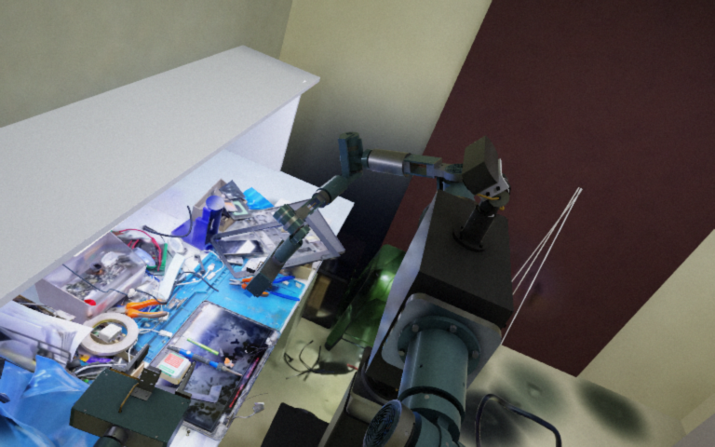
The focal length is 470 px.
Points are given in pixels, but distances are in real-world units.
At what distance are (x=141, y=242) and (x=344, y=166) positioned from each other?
0.63 meters

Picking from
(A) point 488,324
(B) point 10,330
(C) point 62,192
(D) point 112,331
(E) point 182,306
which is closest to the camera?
(A) point 488,324

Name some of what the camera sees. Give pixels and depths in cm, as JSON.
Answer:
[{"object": "long white bar", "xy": [168, 285], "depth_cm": 126.9}, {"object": "black laptop screen panel", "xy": [212, 318], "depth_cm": 125.3}, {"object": "green plastic stool", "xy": [379, 270], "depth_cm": 210.8}, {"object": "dark blue cylinder", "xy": [213, 212], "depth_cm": 137.6}]

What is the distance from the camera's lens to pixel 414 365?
66.4 centimetres

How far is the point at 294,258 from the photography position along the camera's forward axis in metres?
1.46

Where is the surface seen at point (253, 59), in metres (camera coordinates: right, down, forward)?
(-0.378, -0.598, 1.698)

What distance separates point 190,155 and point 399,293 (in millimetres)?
563

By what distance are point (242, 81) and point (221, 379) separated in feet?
2.98

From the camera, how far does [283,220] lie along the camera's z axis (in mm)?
1156

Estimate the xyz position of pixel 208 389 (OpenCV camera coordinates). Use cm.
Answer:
(-34.7, 38.6, 108.3)

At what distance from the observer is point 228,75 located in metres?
1.49

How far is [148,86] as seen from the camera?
1.25 m

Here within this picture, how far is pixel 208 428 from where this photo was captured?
3.314ft

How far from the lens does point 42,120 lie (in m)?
0.96

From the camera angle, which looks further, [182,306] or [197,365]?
[182,306]

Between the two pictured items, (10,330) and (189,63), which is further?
(189,63)

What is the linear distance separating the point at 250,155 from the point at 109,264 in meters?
0.88

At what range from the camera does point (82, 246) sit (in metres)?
0.74
